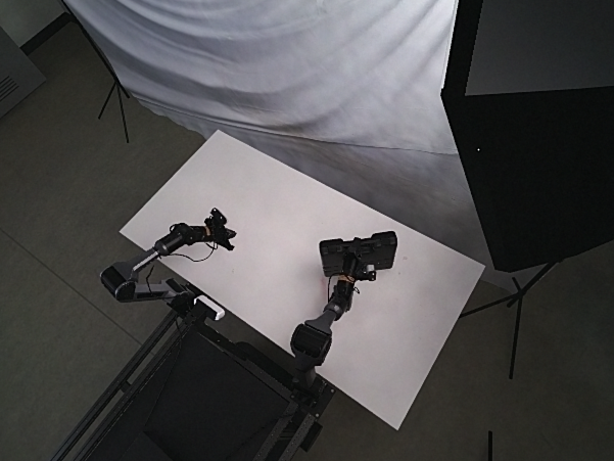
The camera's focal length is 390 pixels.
point (445, 267) depth value: 150 cm
lens-to-point (191, 203) distance: 177 cm
range to point (145, 389): 144 cm
point (385, 241) camera distance: 132 cm
point (526, 124)/point (328, 262) closer to camera: point (526, 124)
distance from point (145, 389) to point (255, 275): 60 cm
est. distance point (191, 203) to point (445, 267): 114 cm
